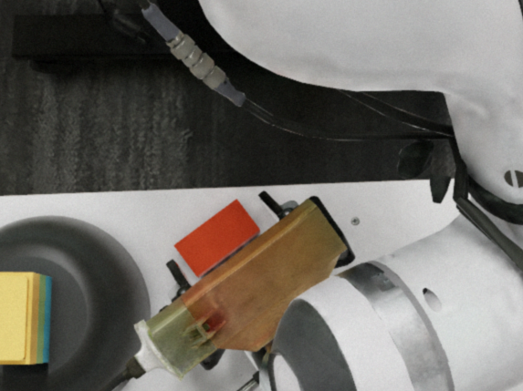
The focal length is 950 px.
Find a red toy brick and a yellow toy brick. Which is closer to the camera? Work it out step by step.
Red toy brick: pixel (209, 241), depth ~ 77.1 cm
Yellow toy brick: pixel (2, 345), depth ~ 65.3 cm
Compare the depths: 65.3 < 77.1
Closer: yellow toy brick
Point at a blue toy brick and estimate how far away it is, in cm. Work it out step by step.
Pixel: (47, 341)
Edges: (45, 362), (49, 276)
Apparent size = sqrt((49 - 45)**2 + (362 - 276)**2) = 86 px
Actual size ~ 6.4 cm
Distance from the camera = focal length * actual size / apparent size = 950 * 6.4 / 86 = 70.7 cm
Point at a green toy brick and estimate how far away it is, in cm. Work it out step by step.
Pixel: (39, 324)
Edges: (39, 363), (42, 275)
Apparent size = sqrt((42 - 39)**2 + (363 - 275)**2) = 88 px
Actual size ~ 6.4 cm
Distance from the camera = focal length * actual size / apparent size = 950 * 6.4 / 88 = 69.1 cm
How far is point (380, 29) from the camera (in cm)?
35.2
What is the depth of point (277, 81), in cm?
167.9
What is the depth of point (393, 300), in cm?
47.7
